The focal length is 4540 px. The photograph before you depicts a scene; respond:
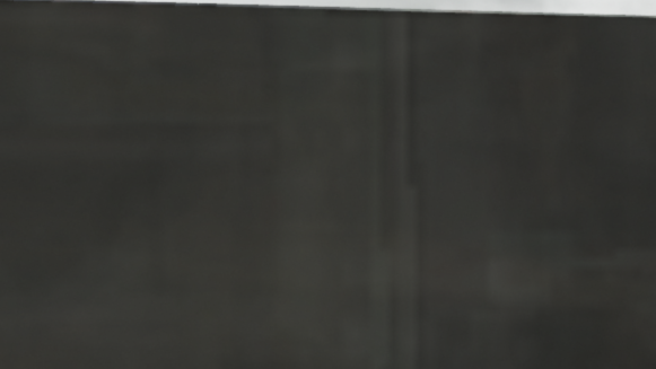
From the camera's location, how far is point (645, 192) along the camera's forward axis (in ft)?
7.31

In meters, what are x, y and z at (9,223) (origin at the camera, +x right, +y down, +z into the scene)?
(-0.155, 0.019, 2.217)

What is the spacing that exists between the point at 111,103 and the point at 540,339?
24.1 centimetres

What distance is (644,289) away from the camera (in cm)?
223.2

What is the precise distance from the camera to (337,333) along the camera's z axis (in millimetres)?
2229

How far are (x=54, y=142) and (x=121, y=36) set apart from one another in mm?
61

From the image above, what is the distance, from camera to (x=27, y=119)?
2213 millimetres

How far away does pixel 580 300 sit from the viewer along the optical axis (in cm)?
223.1

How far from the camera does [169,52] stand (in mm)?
2212

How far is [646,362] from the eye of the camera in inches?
88.01

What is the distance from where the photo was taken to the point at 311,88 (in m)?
2.22

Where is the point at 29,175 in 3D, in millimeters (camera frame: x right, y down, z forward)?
(-145, -4, 2215)

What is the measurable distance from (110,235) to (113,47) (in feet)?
0.30

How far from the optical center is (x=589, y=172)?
2.23 m

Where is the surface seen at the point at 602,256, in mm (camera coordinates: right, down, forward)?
(135, 36, 2230)
